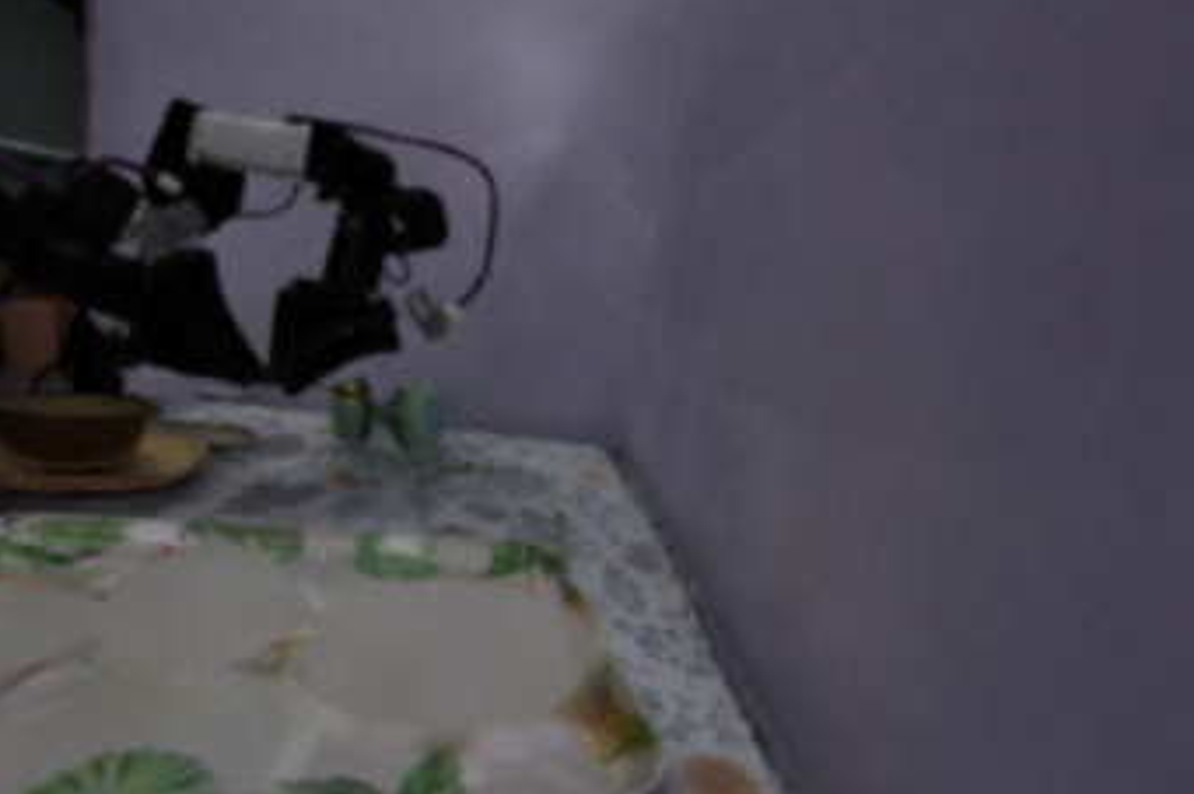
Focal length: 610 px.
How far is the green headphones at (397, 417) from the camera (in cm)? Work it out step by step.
Physical size ≈ 17.5 cm
Edge pixels: (330, 417), (450, 417)
Apparent size = 450 - 330 = 120 px
Depth = focal length * physical size / apparent size = 610 * 17.5 / 120 = 89.0 cm
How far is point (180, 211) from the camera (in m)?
0.50
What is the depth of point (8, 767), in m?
0.26
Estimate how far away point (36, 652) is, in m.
0.33
